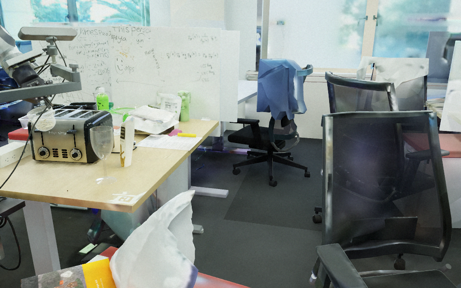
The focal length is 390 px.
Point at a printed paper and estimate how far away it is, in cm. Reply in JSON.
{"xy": [162, 138], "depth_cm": 199.9}
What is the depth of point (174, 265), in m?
0.984
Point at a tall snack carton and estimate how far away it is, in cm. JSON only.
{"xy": [126, 161], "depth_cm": 161.0}
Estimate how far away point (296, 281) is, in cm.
210.4
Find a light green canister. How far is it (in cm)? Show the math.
Position in the image: (186, 99)
Endpoints: (183, 90), (183, 121)
Apparent size = 121 - 90 = 31 px
True size ≈ 18.2 cm
Depth = focal length · true size / apparent size = 390 · 18.2 / 31 = 229.0 cm
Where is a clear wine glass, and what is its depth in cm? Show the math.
Position in the image: (102, 148)
Endpoints: (100, 126), (106, 184)
Apparent size = √((106 - 100)² + (184 - 126)²) = 58 px
True size ≈ 21.9 cm
Depth = focal length · true size / apparent size = 390 · 21.9 / 58 = 147.3 cm
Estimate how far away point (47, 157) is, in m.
1.644
